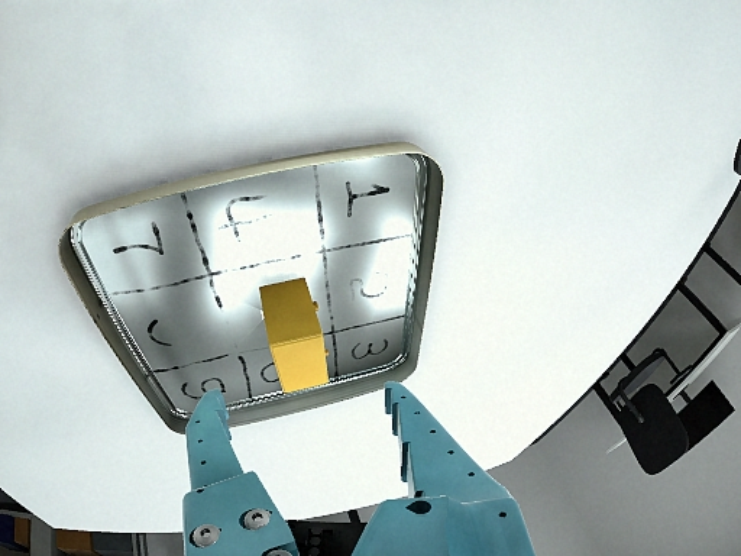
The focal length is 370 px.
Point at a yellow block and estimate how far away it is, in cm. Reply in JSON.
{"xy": [295, 346], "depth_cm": 15.8}
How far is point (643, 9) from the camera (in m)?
0.14
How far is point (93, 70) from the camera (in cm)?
9.3
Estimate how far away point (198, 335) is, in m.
0.19
